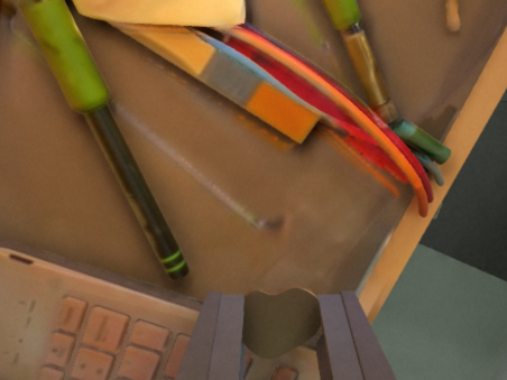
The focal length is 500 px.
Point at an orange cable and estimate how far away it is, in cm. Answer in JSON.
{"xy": [335, 98], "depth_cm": 16.7}
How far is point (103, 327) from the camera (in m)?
0.20
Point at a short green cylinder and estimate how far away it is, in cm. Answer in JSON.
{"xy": [438, 148], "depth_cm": 18.1}
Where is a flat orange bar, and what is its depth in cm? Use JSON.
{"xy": [240, 83], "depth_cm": 17.5}
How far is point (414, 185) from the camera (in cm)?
18.2
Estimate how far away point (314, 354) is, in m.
0.20
